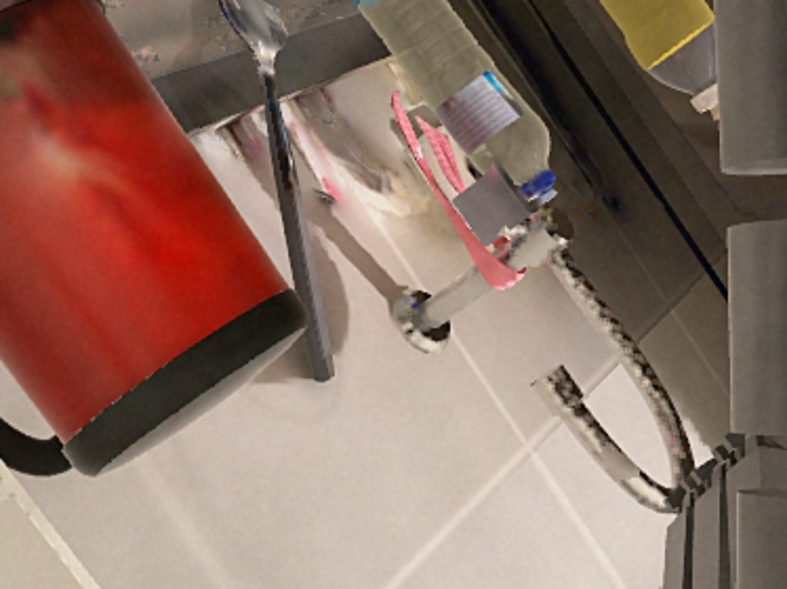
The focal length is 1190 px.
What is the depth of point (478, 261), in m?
0.85
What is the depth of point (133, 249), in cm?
47.9
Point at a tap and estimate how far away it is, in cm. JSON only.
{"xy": [428, 337], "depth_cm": 89.8}
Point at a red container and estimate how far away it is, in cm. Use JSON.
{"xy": [95, 171], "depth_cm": 48.1}
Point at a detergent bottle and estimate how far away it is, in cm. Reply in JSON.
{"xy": [485, 97], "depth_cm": 87.7}
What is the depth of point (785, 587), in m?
0.13
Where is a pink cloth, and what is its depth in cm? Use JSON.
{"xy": [499, 282], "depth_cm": 84.7}
